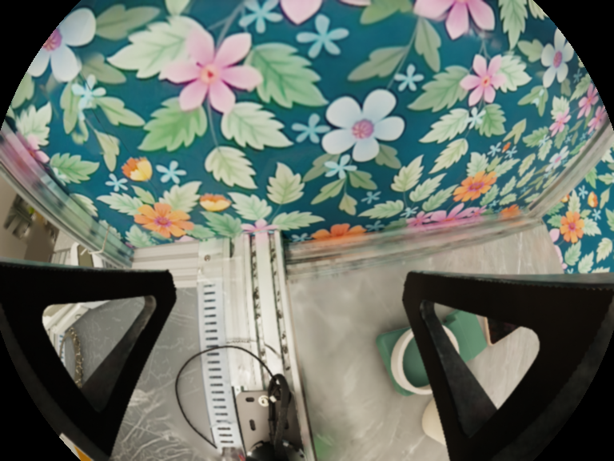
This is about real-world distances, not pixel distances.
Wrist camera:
Checking: how far is point (304, 278) from point (187, 198)? -> 7.4 in
Checking: how far is point (273, 100) from point (316, 26)? -> 2.8 in
Checking: how far is point (231, 168) from point (464, 57)? -> 10.2 in
Estimate depth: point (231, 168). -> 8.5 in
